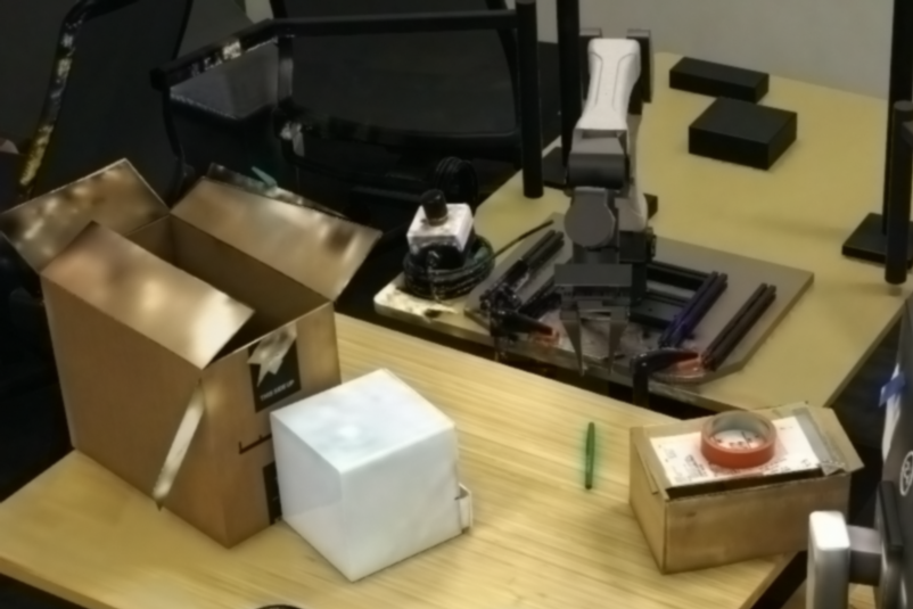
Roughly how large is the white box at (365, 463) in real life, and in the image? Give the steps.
Actual size ≈ 22.6 cm
Edge pixels: (335, 387), (403, 559)
Size in pixels = sqrt((403 - 335)^2 + (559 - 387)^2) = 185 px
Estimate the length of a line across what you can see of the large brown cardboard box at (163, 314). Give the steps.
Actual size ≈ 41.1 cm
Edge pixels: (99, 463), (227, 169)
Size in pixels = sqrt((227 - 99)^2 + (463 - 169)^2) = 321 px
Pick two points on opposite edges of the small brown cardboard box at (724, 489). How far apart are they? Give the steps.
Actual size ≈ 29.3 cm
Edge pixels: (630, 504), (862, 468)
Size in pixels = sqrt((862 - 630)^2 + (504 - 468)^2) = 235 px
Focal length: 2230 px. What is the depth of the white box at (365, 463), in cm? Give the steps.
Distance from the camera = focal length * actual size / size in pixels = 2230 * 22.6 / 185 = 272.4 cm
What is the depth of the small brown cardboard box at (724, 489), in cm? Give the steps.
Distance from the camera = focal length * actual size / size in pixels = 2230 * 29.3 / 235 = 278.0 cm
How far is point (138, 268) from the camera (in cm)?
270.7
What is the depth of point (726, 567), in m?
2.670
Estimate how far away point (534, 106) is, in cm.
339.2
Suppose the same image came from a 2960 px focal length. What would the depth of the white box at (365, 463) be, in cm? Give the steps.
Distance from the camera = focal length * actual size / size in pixels = 2960 * 22.6 / 185 = 361.6 cm
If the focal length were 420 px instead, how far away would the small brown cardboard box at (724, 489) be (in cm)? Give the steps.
Distance from the camera = focal length * actual size / size in pixels = 420 * 29.3 / 235 = 52.4 cm
